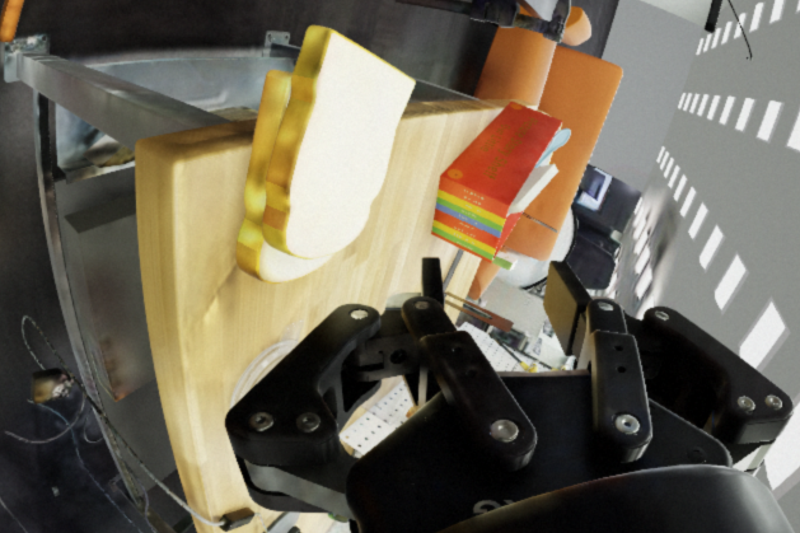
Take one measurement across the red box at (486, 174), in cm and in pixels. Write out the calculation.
Physical size ~ 9.4 cm
Endpoints: (454, 160), (520, 189)
Apparent size = sqrt((520 - 454)**2 + (189 - 160)**2) = 72 px
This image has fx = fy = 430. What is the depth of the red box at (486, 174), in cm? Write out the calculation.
Depth = focal length * physical size / apparent size = 430 * 9.4 / 72 = 56.1 cm
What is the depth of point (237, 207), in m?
0.237
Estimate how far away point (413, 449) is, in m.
0.077
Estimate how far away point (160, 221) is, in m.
0.206
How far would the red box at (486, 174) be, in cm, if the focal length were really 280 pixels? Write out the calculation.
Depth = focal length * physical size / apparent size = 280 * 9.4 / 72 = 36.6 cm
